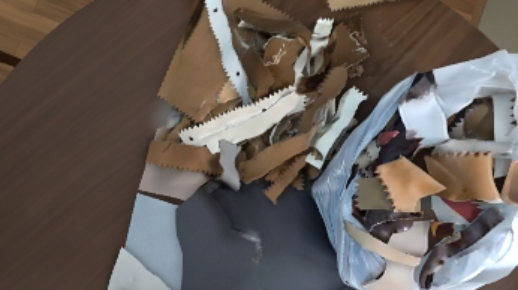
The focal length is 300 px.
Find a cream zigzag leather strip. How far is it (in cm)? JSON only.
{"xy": [208, 129], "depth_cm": 48.4}
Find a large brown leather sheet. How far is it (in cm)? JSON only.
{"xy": [187, 91], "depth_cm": 50.5}
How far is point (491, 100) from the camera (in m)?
0.39
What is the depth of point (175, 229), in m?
0.49
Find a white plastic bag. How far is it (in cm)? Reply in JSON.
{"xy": [472, 262], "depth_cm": 35.0}
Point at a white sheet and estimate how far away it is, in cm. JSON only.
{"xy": [138, 280], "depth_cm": 47.8}
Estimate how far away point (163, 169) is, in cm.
49.7
